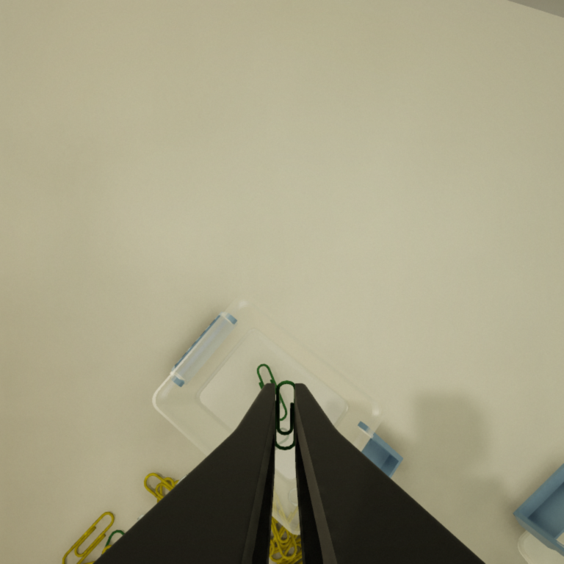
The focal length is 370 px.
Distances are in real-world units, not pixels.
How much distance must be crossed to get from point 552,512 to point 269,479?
14.6 centimetres

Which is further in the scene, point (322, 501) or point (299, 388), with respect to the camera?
point (299, 388)

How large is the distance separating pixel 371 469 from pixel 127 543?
0.04 meters

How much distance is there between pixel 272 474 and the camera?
0.337 feet

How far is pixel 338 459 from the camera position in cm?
7.2

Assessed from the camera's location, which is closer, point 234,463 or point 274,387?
point 234,463

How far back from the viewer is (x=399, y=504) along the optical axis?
58 millimetres

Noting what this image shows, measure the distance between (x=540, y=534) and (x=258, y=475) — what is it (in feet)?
0.52

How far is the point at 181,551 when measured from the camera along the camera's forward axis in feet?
0.16

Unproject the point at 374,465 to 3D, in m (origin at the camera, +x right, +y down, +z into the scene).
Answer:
(0.017, 0.034, 0.070)

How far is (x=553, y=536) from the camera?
157mm

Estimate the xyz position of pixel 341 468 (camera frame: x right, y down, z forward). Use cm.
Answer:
(1.1, 3.4, 6.9)

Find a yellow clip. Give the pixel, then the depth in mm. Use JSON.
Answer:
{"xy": [81, 555], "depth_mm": 171}

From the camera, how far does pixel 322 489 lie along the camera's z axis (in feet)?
0.20

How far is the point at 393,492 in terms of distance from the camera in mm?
61

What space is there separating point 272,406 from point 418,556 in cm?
5.4

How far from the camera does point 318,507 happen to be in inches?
2.51

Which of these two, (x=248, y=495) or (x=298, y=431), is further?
(x=298, y=431)
